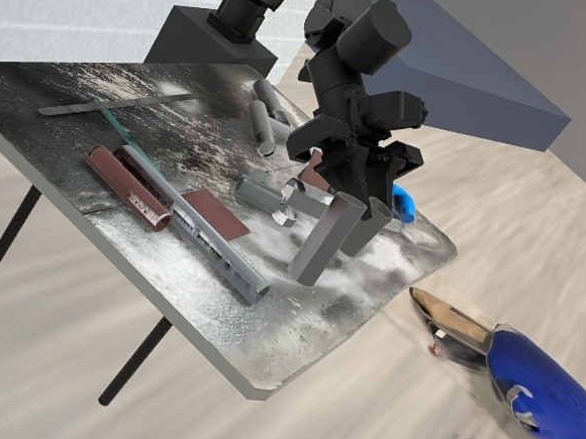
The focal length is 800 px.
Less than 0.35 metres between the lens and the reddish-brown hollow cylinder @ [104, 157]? No.
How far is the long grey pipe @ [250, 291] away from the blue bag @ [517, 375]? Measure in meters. 0.76 metres.
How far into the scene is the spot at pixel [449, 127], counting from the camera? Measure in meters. 2.64 metres.
